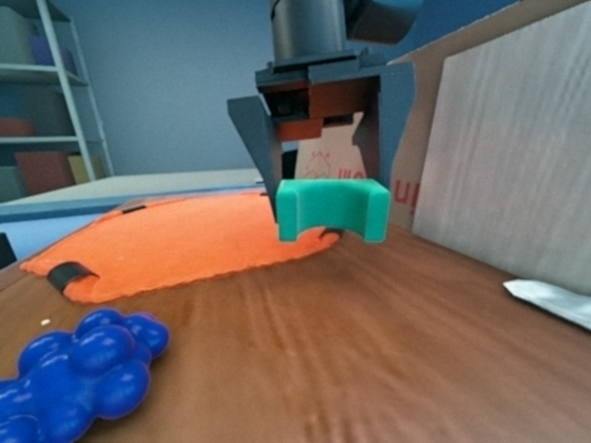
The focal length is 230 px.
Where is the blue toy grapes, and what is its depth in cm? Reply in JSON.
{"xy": [85, 390], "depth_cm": 7.2}
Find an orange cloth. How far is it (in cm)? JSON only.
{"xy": [182, 243], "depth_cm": 22.2}
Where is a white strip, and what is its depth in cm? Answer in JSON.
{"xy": [553, 296], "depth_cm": 12.3}
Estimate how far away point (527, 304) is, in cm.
12.7
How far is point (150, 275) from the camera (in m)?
0.165
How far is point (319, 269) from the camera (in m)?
0.171
